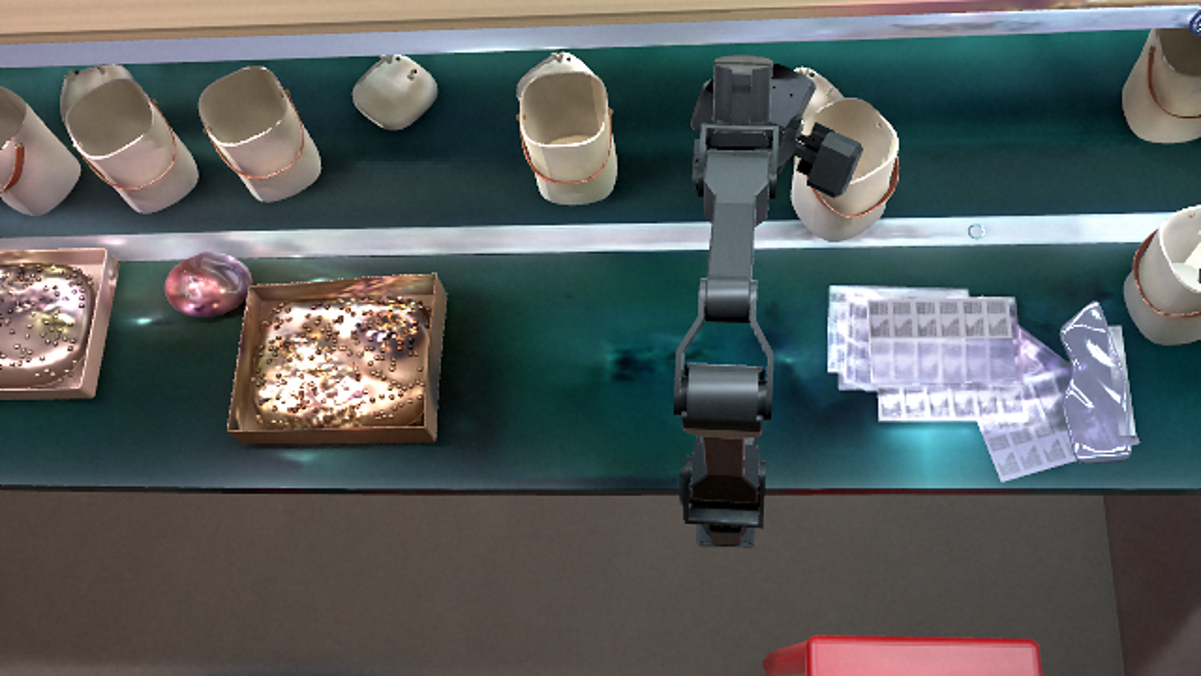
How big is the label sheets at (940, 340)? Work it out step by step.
Real size ~ 16.5 cm
Opposite edges: (869, 340), (1012, 340)
Apparent size = 1012 - 869 = 143 px
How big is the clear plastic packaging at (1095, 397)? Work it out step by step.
Real size ~ 18.8 cm
Opposite edges: (1083, 308), (1104, 463)
Apparent size = sqrt((1104 - 1083)**2 + (463 - 308)**2) = 156 px
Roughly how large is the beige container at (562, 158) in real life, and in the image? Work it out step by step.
Real size ~ 16.9 cm
Opposite edges: (559, 71), (574, 204)
Apparent size = sqrt((574 - 559)**2 + (204 - 71)**2) = 134 px
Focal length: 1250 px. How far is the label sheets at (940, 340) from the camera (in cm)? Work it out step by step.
Distance = focal length * real size / apparent size = 1250 * 16.5 / 143 = 144.2 cm
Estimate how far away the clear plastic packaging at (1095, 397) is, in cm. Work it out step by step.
Distance = focal length * real size / apparent size = 1250 * 18.8 / 156 = 150.6 cm
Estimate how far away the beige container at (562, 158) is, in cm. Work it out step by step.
Distance = focal length * real size / apparent size = 1250 * 16.9 / 134 = 157.6 cm
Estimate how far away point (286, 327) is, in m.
1.525
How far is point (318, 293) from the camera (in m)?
1.560
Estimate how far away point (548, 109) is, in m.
1.567
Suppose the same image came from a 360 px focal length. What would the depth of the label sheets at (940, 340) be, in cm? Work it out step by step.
Distance = focal length * real size / apparent size = 360 * 16.5 / 143 = 41.5 cm
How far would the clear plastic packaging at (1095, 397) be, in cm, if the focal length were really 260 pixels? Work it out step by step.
Distance = focal length * real size / apparent size = 260 * 18.8 / 156 = 31.3 cm
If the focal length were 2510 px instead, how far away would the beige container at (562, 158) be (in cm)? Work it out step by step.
Distance = focal length * real size / apparent size = 2510 * 16.9 / 134 = 316.6 cm
